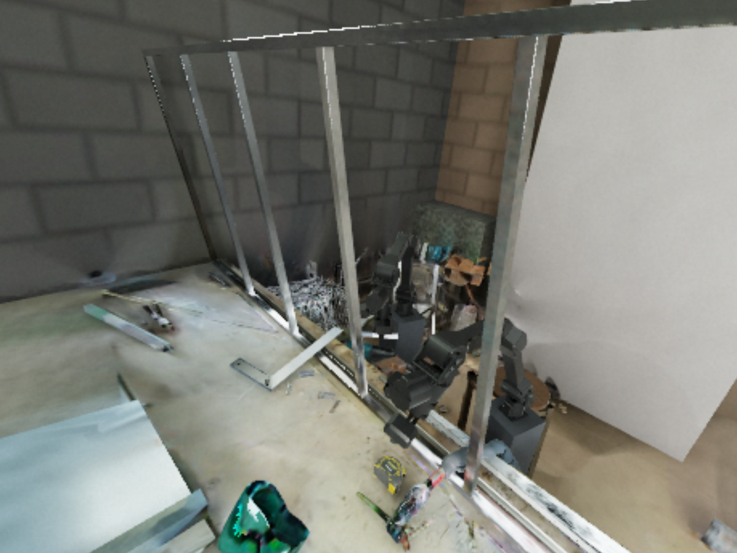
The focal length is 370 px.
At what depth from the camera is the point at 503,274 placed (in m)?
0.52

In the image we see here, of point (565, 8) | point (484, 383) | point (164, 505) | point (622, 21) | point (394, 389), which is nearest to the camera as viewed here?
point (622, 21)

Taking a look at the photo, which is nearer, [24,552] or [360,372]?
[24,552]

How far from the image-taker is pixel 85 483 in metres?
0.82

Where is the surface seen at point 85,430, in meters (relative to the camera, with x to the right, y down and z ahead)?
(-0.673, 0.374, 0.947)

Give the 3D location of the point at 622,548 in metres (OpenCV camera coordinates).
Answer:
(0.549, 0.587, 0.749)

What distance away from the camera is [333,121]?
27.69 inches

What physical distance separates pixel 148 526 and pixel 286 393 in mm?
447

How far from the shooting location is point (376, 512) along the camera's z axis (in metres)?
0.79

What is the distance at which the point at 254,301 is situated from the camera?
1.60 metres

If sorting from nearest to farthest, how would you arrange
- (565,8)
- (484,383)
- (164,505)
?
(565,8)
(484,383)
(164,505)

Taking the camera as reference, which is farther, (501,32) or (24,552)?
(24,552)

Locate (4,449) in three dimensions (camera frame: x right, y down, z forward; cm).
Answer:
(-80.4, 38.9, 89.0)

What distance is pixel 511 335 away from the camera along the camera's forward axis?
2.685 ft

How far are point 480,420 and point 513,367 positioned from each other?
29.6 centimetres

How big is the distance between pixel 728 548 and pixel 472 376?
122.5 centimetres

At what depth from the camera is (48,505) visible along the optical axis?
0.78m

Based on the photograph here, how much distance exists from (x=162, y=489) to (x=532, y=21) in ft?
3.38

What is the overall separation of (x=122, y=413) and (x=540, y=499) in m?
1.06

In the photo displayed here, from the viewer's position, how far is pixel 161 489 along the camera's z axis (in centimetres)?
81.7

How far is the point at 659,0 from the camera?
284 mm

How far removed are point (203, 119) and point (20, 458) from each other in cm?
102.6

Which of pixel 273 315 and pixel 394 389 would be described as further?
pixel 273 315
